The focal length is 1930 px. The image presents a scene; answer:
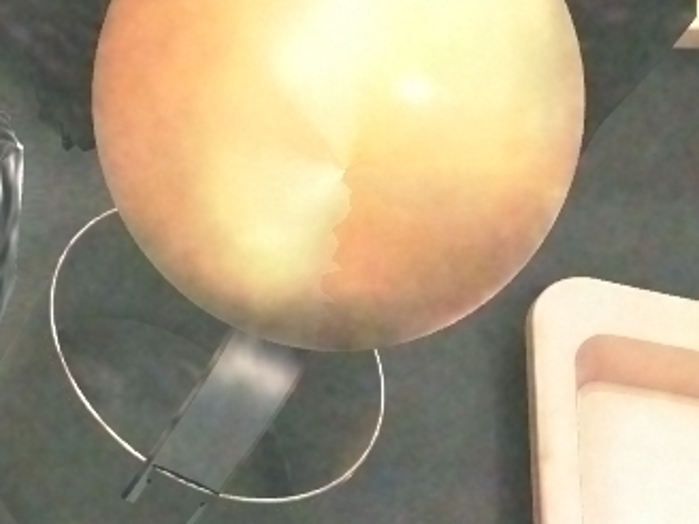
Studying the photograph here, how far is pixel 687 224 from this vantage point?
16.72 inches

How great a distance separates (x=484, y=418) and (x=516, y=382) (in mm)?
13

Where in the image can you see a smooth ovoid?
(342, 7)

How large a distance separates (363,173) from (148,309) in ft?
0.643

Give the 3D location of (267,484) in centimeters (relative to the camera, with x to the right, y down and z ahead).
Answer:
(-1.4, 3.8, 33.1)

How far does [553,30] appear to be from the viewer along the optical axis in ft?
0.501

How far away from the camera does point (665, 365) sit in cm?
38.1

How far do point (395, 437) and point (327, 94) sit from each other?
0.702 feet

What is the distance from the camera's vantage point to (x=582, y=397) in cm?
37.4

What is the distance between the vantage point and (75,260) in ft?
1.011

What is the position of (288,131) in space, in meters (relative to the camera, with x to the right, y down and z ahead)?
(-0.004, -0.010, 0.141)

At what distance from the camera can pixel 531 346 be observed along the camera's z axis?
0.363 metres

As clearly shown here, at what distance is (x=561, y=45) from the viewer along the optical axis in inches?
6.05

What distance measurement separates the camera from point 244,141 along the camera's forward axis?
0.467 feet
